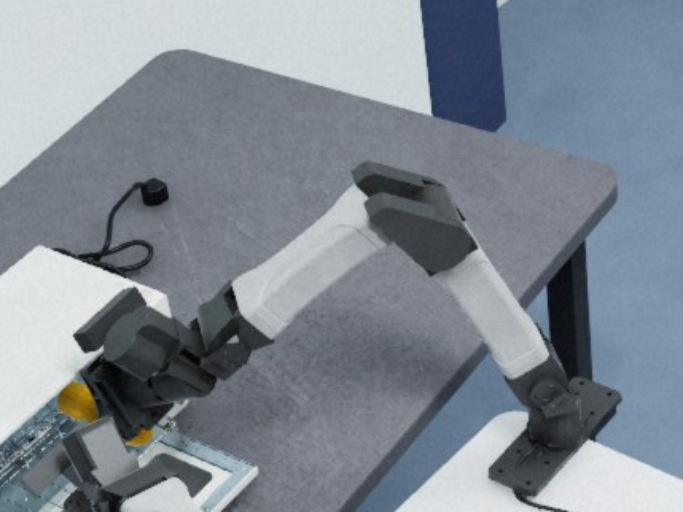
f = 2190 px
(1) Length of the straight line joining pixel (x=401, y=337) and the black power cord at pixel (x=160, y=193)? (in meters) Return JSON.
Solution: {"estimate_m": 0.47}
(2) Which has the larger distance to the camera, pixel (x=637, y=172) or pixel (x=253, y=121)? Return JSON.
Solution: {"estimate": "pixel (x=637, y=172)"}
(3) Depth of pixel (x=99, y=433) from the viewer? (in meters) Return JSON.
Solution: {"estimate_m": 2.18}
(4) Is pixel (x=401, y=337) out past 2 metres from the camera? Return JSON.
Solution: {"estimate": true}
